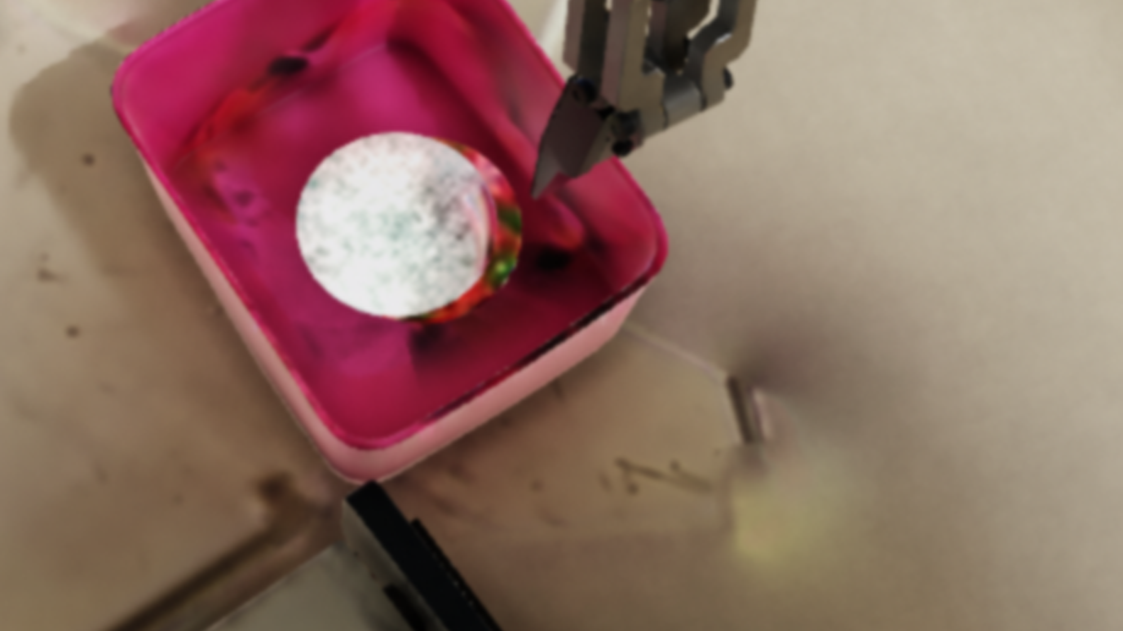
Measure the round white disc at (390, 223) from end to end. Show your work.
Real size ~ 5.3 cm
Edges: (296, 223), (496, 223)
Size in pixels = 496 - 296 = 200 px
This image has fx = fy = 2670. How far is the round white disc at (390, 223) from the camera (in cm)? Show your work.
Distance = focal length * real size / size in pixels = 2670 * 5.3 / 200 = 70.8 cm
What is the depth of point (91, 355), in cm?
72.5
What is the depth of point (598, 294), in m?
0.72
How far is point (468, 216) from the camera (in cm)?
70.6
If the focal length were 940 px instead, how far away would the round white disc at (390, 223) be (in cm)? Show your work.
Distance = focal length * real size / size in pixels = 940 * 5.3 / 200 = 24.9 cm
